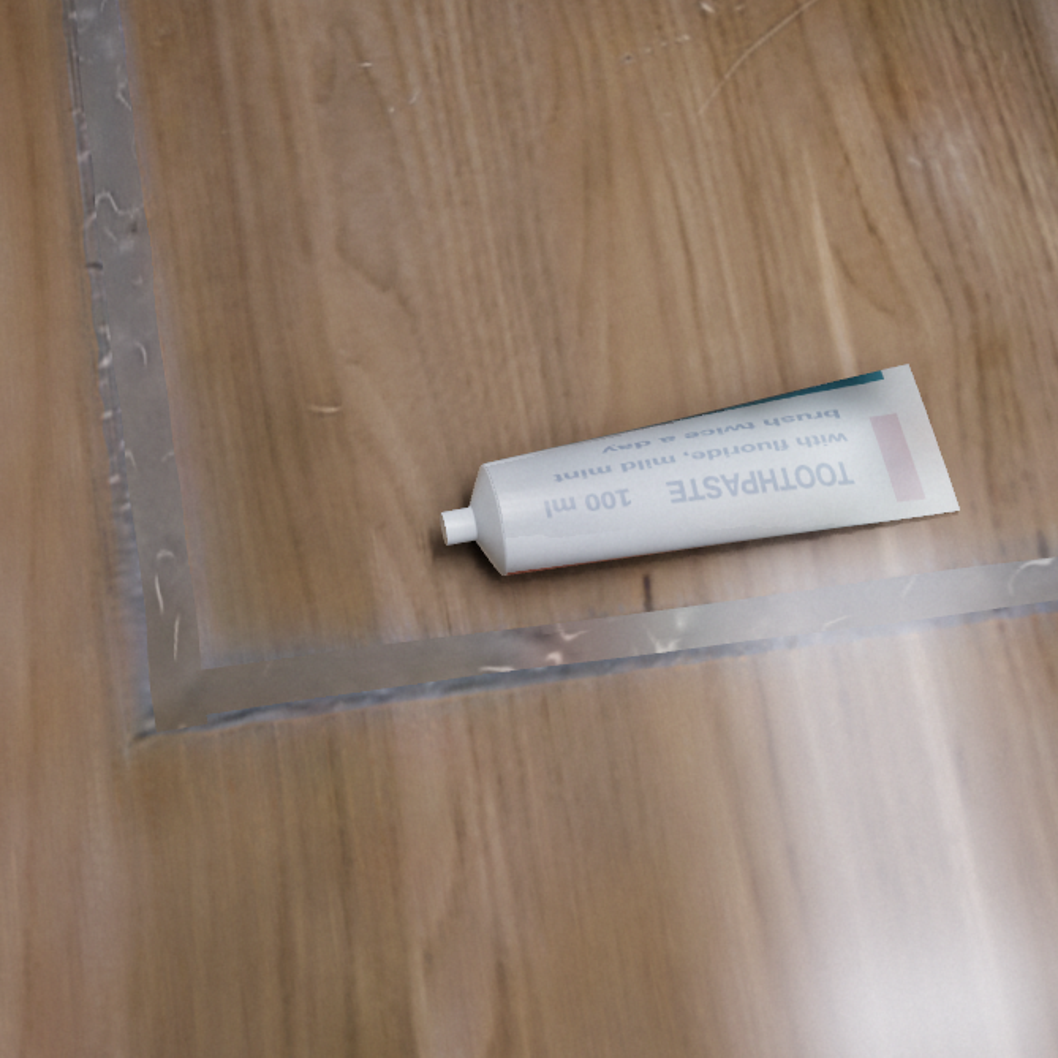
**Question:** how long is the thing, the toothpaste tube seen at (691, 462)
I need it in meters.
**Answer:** 0.17 metres

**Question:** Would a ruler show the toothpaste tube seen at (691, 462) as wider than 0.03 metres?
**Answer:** yes

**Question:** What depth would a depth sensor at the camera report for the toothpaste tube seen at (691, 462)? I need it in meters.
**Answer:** 0.81 metres

